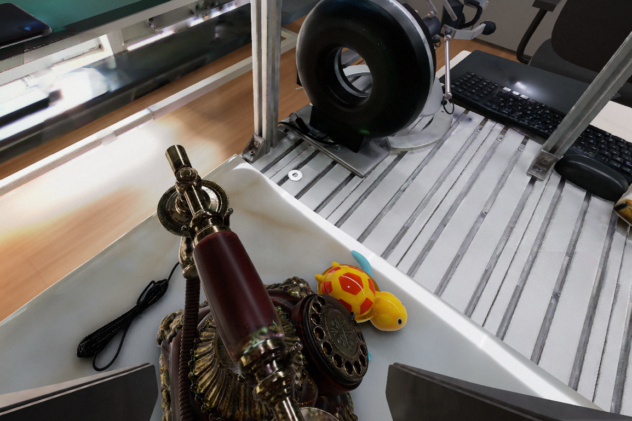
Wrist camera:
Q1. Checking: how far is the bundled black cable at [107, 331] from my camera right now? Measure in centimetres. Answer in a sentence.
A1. I'd say 40.2 centimetres.

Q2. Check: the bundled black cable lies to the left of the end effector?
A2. Yes

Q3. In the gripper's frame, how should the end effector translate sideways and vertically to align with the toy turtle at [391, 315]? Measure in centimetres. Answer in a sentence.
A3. Shift 12.9 centimetres right and 20.4 centimetres down.

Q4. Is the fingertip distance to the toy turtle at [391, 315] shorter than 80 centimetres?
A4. Yes

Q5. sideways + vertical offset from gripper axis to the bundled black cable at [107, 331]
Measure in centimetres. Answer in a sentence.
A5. Go 19.8 centimetres left and 22.3 centimetres down.

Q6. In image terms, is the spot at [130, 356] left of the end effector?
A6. Yes

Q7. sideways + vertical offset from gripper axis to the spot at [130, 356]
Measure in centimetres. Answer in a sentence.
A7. It's 17.0 centimetres left and 24.8 centimetres down.

